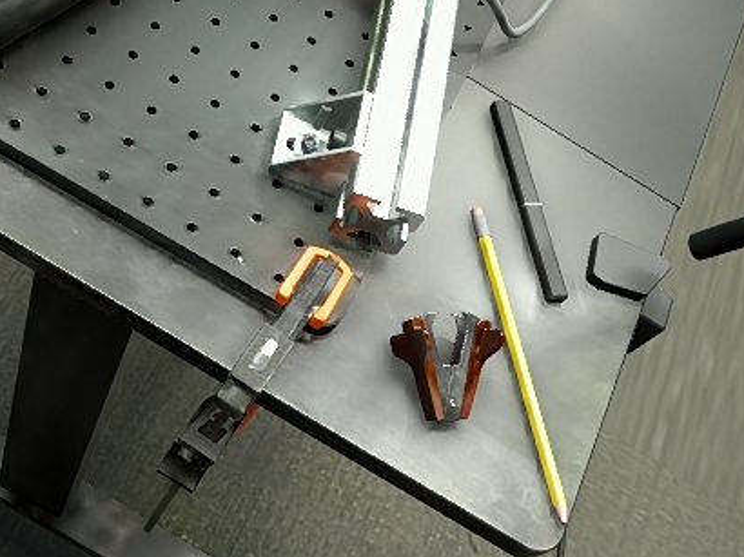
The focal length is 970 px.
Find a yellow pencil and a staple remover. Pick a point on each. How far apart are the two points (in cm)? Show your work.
Yellow pencil: pixel (519, 372), depth: about 51.9 cm
Staple remover: pixel (449, 403), depth: about 48.9 cm
Gap across the image: about 4.7 cm
Depth gap = 51.9 - 48.9 = 3.0 cm
Total distance = sqrt(gap across the image^2 + depth gap^2) = sqrt(4.7^2 + 3.0^2) = 5.6 cm
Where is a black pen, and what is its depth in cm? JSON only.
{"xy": [538, 234], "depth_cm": 55.4}
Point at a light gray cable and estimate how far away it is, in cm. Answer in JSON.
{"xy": [514, 33], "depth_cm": 59.8}
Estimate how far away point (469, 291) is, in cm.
53.7
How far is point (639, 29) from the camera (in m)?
0.660
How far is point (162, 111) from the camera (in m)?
0.513
